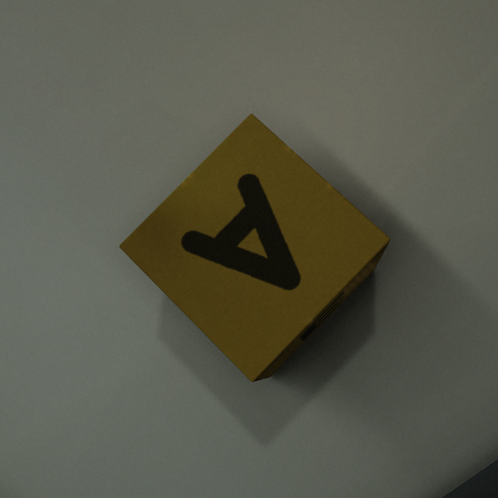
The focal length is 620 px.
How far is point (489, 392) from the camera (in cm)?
19.2
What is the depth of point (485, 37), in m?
0.21
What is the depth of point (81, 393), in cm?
20.5
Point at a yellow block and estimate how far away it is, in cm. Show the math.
Position in the image: (242, 231)
Edges: (187, 177), (327, 317)
Size in pixels = √((327 − 187)² + (317 − 177)²) = 198 px
True size ≈ 5.3 cm
Depth = focal length × true size ÷ size in pixels = 620 × 5.3 ÷ 198 = 16.6 cm
